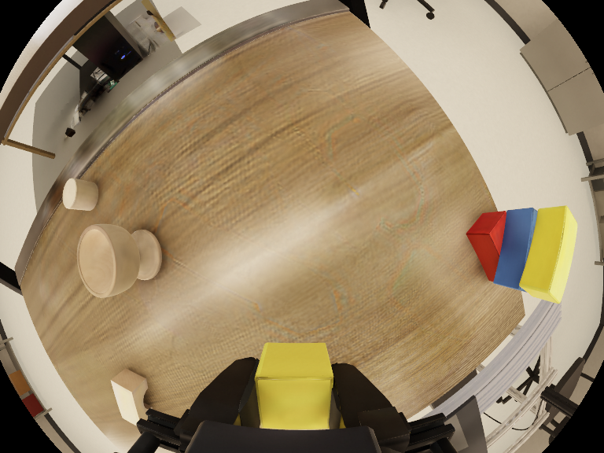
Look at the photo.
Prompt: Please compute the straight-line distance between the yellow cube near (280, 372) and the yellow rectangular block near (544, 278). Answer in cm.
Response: Straight line: 16.1cm.

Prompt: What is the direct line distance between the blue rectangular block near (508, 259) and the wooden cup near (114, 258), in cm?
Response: About 26.9cm.

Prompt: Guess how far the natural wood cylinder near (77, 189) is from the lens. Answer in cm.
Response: About 13.1cm.

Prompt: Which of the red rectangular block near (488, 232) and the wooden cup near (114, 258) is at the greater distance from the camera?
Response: My answer is the red rectangular block.

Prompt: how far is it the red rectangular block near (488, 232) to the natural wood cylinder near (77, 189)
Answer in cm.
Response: Estimated: 34.7cm.

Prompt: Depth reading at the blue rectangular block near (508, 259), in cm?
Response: Maybe 12.1cm.

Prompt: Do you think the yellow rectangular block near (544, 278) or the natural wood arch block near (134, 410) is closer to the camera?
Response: The nearer one is the yellow rectangular block.

